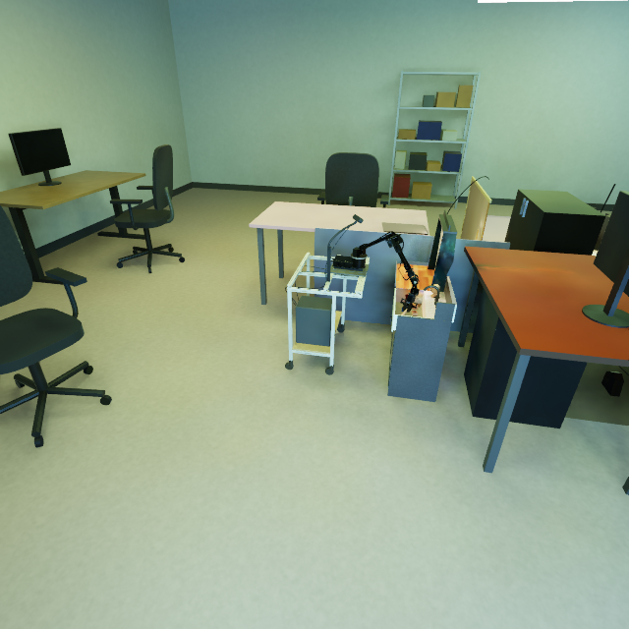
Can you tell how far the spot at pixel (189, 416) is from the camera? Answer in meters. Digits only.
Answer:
2.23
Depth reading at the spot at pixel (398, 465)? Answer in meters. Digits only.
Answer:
1.95
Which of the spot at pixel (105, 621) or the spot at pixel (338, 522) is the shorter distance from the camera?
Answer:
spot at pixel (105, 621)
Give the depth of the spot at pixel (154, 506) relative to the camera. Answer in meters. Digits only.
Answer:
1.74
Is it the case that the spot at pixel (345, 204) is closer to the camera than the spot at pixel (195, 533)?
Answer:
No.
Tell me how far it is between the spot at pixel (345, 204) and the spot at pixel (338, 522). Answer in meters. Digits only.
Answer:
2.68
